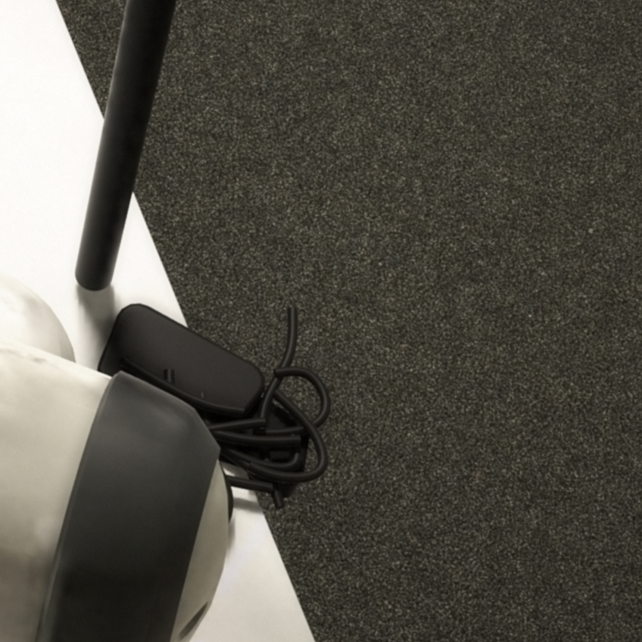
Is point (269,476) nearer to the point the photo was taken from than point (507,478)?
yes

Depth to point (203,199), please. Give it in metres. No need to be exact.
2.4

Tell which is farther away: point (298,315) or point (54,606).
point (298,315)

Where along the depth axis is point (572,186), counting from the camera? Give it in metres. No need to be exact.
2.5

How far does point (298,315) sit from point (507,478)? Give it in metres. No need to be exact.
0.3

